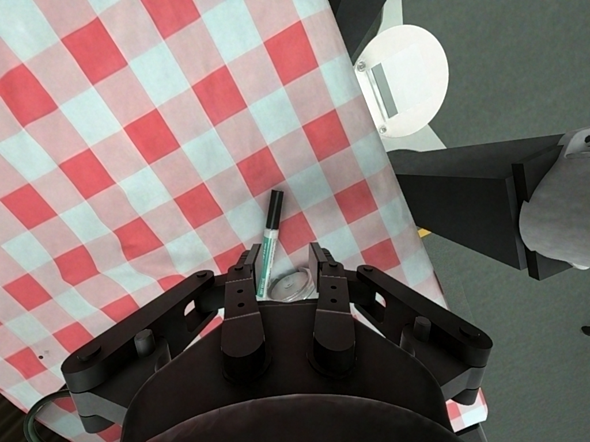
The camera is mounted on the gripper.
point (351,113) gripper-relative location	0.072 m to the right, 0.124 m up, 0.085 m forward
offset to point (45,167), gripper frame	0.249 m to the left, 0.069 m up, 0.086 m forward
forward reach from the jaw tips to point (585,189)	0.043 m
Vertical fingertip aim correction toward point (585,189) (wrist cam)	up
